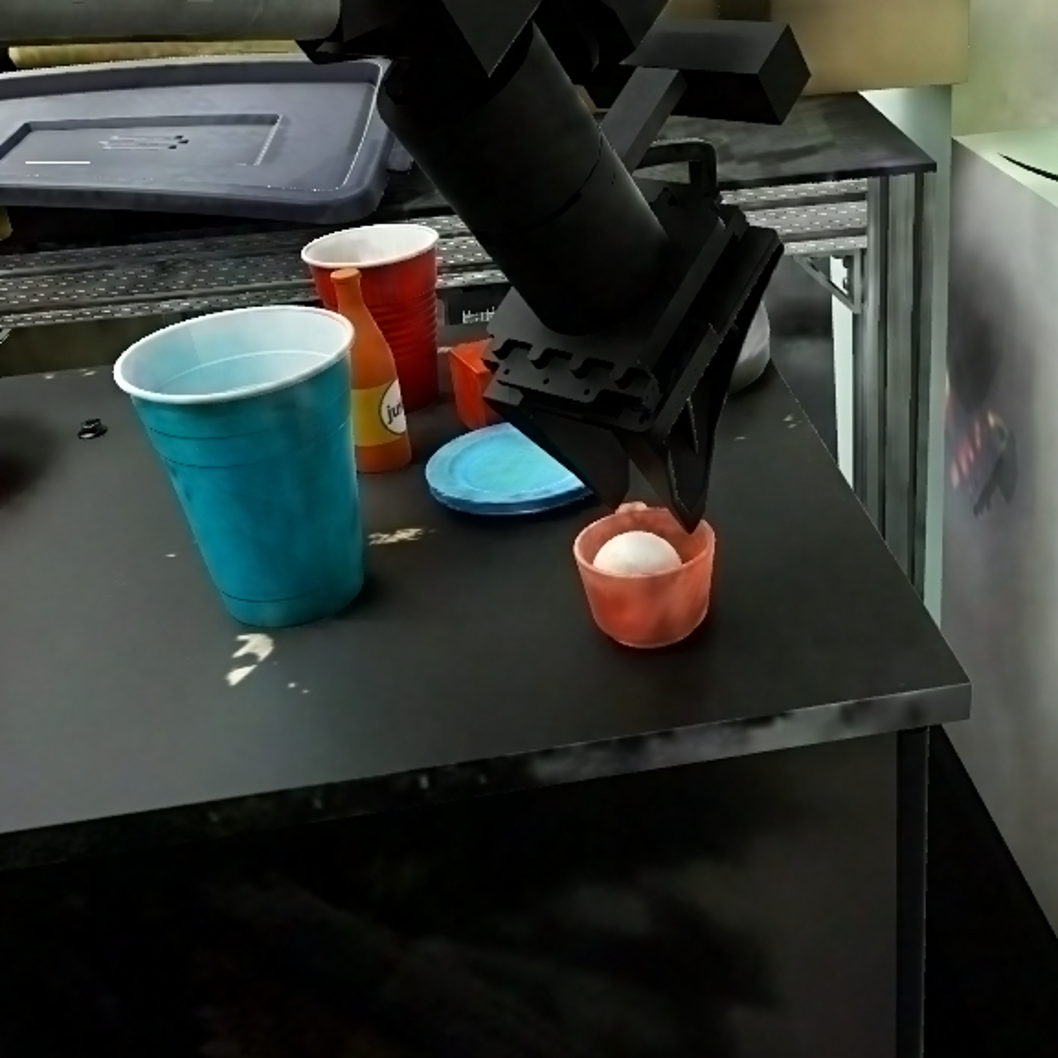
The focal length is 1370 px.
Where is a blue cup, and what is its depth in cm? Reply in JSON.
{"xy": [291, 502], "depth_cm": 57.4}
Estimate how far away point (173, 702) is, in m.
0.562
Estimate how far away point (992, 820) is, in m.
1.479
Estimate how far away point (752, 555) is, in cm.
63.8
